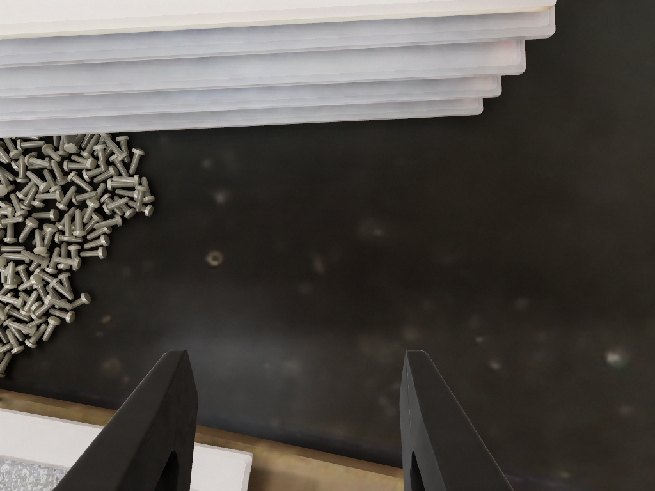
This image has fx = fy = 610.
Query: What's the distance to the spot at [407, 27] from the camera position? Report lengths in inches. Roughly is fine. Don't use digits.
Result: Five inches
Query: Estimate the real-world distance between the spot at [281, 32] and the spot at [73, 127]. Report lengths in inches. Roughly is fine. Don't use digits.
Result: Three inches
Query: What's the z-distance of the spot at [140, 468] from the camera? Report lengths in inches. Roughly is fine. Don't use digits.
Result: Three inches
